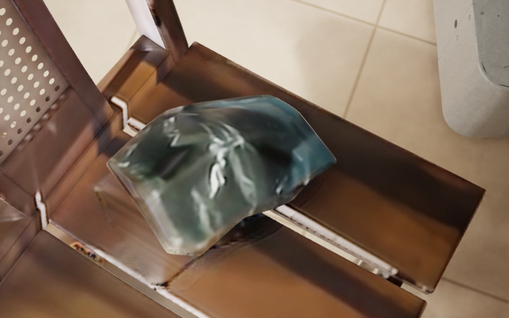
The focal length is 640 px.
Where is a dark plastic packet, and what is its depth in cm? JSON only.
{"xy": [225, 149], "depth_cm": 59.5}
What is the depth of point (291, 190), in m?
0.622
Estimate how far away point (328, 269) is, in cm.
66.9
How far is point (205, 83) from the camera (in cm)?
73.8
